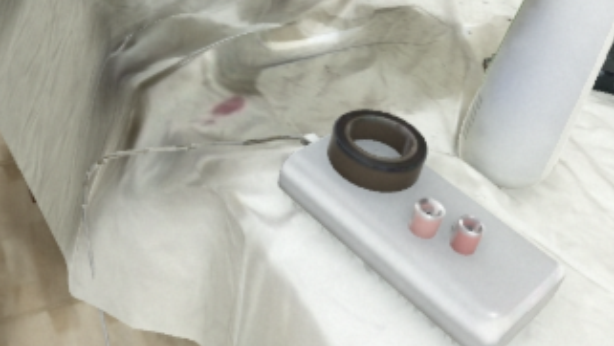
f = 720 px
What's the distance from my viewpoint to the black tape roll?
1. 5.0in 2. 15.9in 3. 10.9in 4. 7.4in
2
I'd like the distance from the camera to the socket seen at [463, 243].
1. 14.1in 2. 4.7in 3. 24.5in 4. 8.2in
1
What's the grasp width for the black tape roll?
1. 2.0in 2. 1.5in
1
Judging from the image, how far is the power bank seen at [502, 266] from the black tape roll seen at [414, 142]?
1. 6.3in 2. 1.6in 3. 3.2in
3
